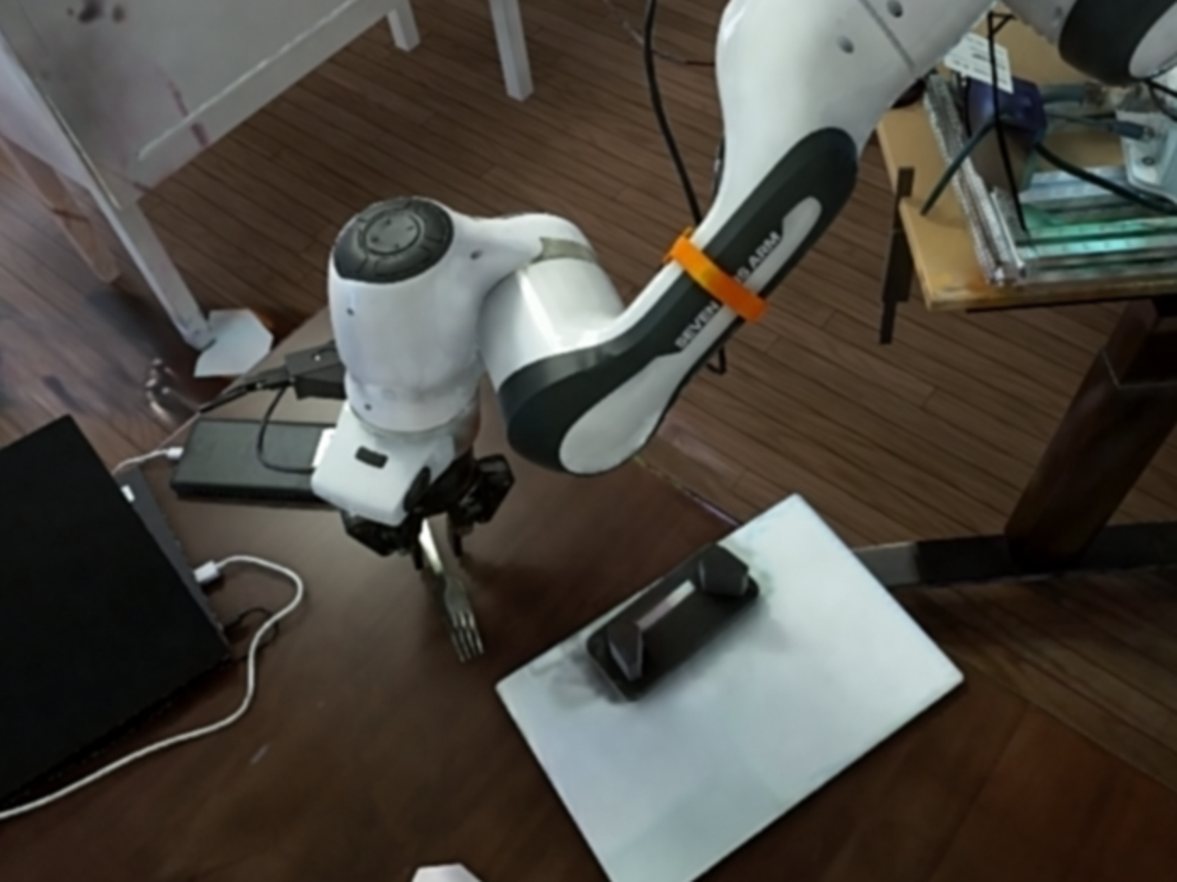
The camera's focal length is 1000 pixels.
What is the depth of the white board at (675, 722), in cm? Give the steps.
Actual span ≈ 29.9 cm
Opposite edges: (564, 805), (874, 576)
Span in the image = √((874 - 564)² + (805 - 576)²) = 385 px
Distance from the camera = focal length × actual span / span in the image = 1000 × 29.9 / 385 = 77.7 cm
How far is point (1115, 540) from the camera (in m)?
1.53
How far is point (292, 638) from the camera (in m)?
0.83
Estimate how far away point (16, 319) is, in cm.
212.7
